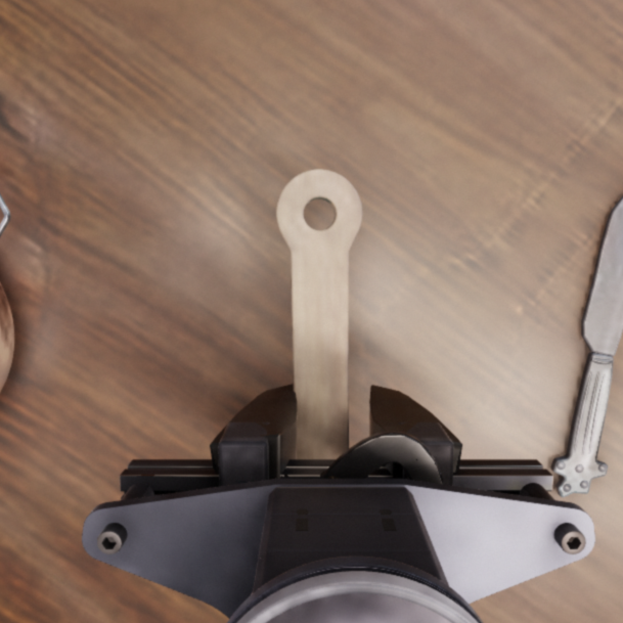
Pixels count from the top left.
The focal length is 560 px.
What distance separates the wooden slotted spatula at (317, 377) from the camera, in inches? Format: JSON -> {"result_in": 6.7}
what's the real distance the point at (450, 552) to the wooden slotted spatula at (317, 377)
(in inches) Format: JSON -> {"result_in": 2.6}
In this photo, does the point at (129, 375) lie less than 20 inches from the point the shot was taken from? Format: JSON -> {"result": true}
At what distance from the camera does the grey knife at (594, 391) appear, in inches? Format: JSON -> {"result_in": 8.4}
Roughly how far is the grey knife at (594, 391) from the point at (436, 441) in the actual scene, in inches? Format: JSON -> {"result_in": 4.6}
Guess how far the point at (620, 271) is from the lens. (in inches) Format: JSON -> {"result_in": 8.3}
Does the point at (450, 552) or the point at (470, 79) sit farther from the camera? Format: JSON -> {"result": "point at (470, 79)"}
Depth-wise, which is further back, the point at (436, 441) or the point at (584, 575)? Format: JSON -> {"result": "point at (584, 575)"}
